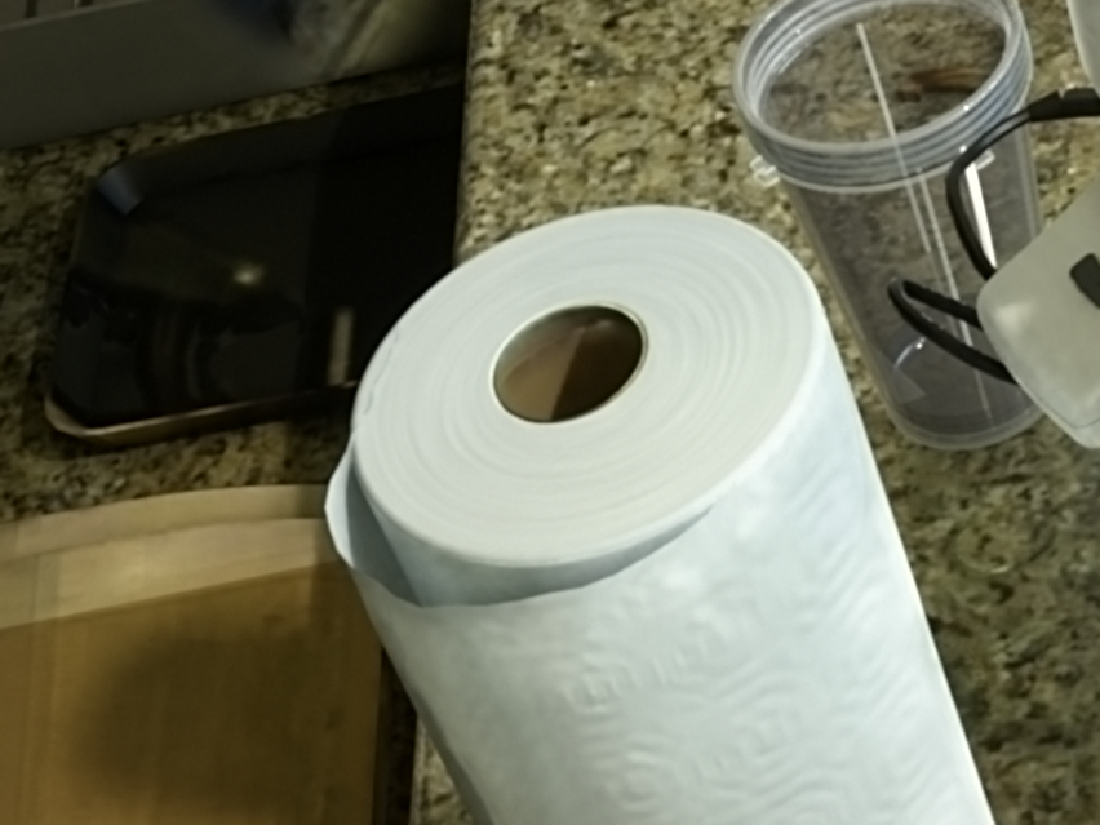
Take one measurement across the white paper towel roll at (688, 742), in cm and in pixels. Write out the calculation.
Actual size ≈ 13.7 cm
Endpoints: (470, 816), (938, 658)
Apparent size = sqrt((938 - 470)^2 + (816 - 658)^2) = 494 px
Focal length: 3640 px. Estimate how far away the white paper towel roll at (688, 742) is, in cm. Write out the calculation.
Distance from the camera = focal length * actual size / apparent size = 3640 * 13.7 / 494 = 100.9 cm
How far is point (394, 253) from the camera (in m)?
1.634
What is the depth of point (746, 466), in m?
0.919
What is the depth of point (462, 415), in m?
0.959
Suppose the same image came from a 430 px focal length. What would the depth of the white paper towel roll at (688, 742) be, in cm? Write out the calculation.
Distance from the camera = focal length * actual size / apparent size = 430 * 13.7 / 494 = 11.9 cm
